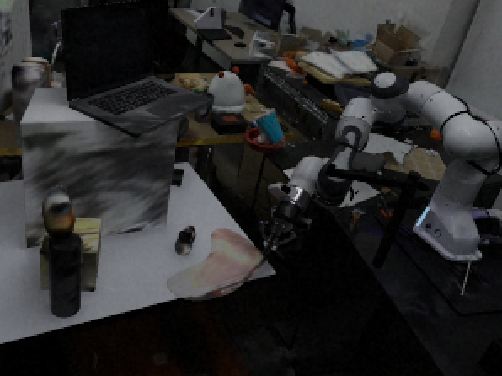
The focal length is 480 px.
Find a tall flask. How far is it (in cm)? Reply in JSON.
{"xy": [66, 250], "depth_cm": 109.3}
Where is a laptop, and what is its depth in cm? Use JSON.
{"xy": [123, 31], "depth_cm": 141.6}
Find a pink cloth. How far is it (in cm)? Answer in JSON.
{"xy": [223, 272], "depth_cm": 143.2}
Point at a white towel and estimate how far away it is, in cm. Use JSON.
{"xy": [383, 144], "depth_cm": 223.8}
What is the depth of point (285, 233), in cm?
142.4
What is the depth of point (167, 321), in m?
2.058
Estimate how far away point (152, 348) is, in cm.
192.7
